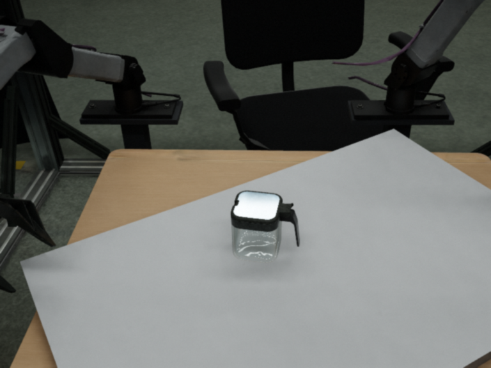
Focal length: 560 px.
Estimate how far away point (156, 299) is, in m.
0.834
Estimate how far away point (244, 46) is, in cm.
170.7
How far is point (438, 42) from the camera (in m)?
1.096
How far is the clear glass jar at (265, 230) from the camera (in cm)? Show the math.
Actual size: about 11.2 cm
Edge pixels: (265, 192), (265, 262)
Apparent size = 262 - 192 = 70 px
Depth = focal length * actual size / apparent size = 560 * 11.2 / 70 = 89.6 cm
